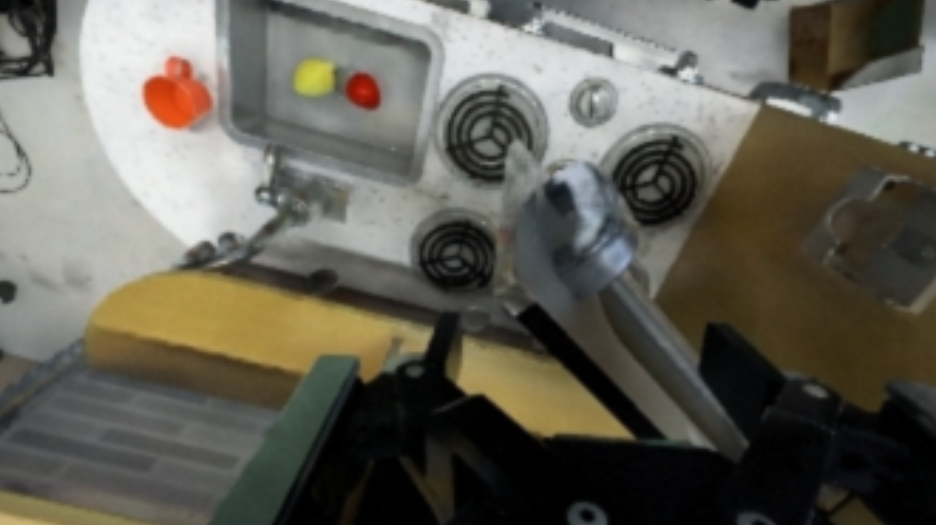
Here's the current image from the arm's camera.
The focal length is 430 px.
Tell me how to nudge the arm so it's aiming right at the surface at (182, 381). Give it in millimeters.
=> left 322mm, then down 156mm
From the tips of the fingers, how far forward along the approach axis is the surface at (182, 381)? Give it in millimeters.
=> 162mm
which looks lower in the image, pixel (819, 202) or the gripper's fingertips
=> the gripper's fingertips
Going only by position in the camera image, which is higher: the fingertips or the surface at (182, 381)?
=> the fingertips
